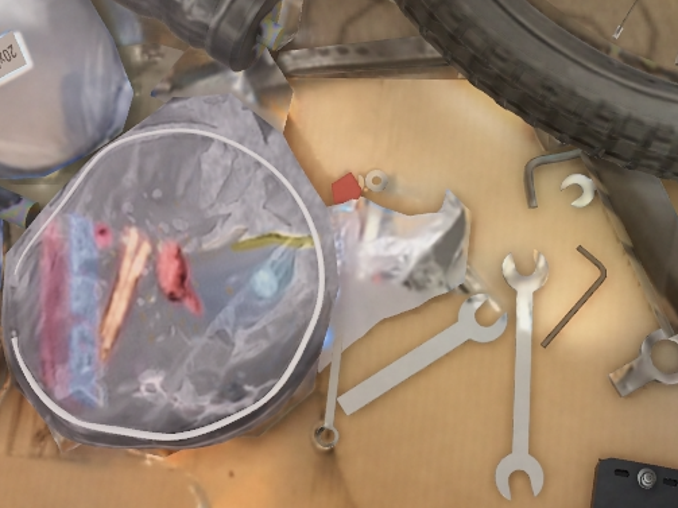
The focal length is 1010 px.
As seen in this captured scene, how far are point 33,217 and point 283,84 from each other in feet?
0.746

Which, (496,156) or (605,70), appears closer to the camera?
(605,70)

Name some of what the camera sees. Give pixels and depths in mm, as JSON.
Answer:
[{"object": "silver-grey metal ring", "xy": [649, 372], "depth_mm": 756}, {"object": "dark grey water bottle", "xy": [250, 2], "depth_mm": 744}, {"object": "bicycle wheel", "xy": [578, 77], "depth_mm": 686}, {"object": "round translucent plastic pouch", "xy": [117, 266], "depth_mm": 781}, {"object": "flat metal bar", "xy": [302, 58], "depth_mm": 831}, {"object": "spanner", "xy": [347, 400], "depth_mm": 766}]

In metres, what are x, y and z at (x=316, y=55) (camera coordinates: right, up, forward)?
(-0.019, 0.163, 0.831)

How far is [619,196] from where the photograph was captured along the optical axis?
2.495ft

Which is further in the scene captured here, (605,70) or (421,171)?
(421,171)

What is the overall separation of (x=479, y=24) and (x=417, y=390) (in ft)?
0.901

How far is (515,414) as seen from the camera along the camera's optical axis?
757 mm

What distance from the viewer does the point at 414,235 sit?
783 mm

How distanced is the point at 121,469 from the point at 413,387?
0.228 m

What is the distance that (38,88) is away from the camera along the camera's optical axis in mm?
808

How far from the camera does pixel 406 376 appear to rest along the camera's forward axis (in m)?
0.768

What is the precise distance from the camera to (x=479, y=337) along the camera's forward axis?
0.773 metres

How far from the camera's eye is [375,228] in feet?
2.572

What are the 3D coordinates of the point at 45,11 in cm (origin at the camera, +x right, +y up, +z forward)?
(-23.5, 19.4, 81.2)

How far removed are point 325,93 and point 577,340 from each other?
0.283 meters

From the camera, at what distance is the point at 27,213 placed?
794mm

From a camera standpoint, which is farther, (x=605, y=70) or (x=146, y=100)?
(x=146, y=100)
